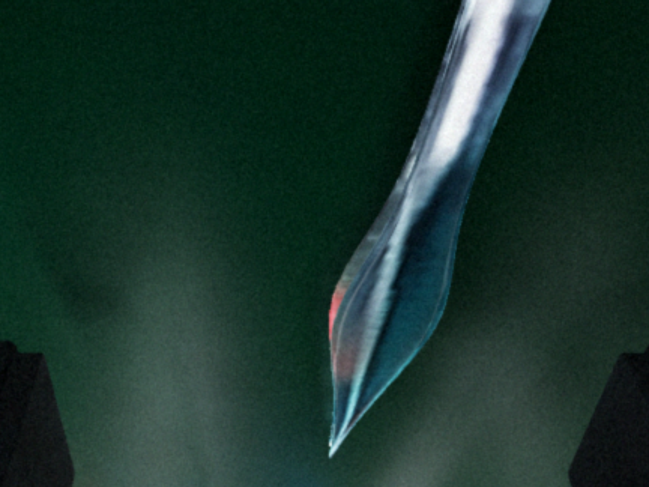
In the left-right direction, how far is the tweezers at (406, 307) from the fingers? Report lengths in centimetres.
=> 1.0 centimetres right
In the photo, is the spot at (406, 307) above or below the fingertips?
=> above
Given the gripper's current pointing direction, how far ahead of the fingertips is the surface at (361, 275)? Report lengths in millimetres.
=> approximately 10 millimetres
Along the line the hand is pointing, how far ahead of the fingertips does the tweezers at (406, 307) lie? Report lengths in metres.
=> approximately 0.012 metres
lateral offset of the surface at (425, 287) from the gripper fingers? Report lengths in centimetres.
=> 1.2 centimetres right
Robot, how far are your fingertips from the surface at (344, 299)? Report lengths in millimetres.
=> approximately 15 millimetres
